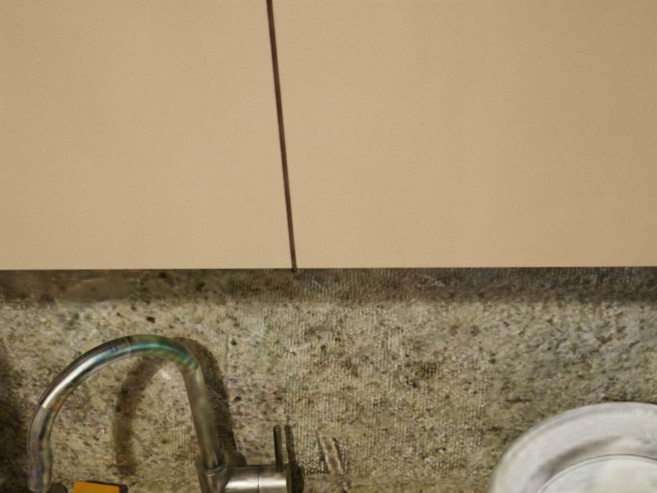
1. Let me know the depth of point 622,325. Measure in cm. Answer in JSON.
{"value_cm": 88.0}
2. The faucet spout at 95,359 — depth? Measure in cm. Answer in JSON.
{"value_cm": 78.1}
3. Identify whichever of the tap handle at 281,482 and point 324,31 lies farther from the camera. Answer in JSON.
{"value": "tap handle at 281,482"}
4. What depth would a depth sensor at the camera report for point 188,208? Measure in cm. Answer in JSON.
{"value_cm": 46.6}
